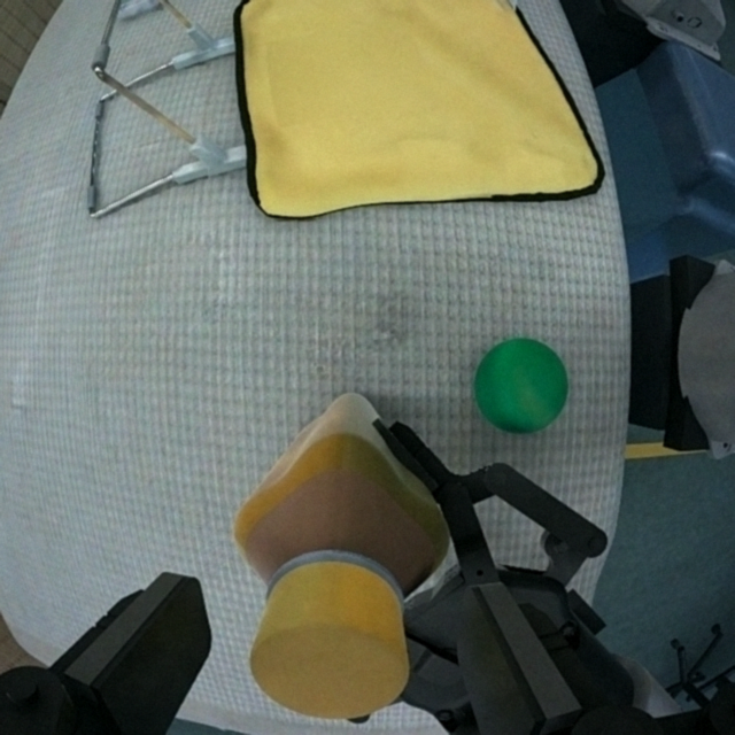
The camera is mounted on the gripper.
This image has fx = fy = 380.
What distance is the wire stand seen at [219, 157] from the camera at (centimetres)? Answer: 23.5cm.
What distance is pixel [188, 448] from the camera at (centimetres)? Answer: 25.9cm.
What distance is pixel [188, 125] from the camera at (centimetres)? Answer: 25.5cm.
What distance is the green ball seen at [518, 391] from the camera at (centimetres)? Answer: 20.2cm.
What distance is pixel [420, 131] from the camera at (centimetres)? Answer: 25.3cm.
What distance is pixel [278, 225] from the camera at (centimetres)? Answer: 25.7cm.
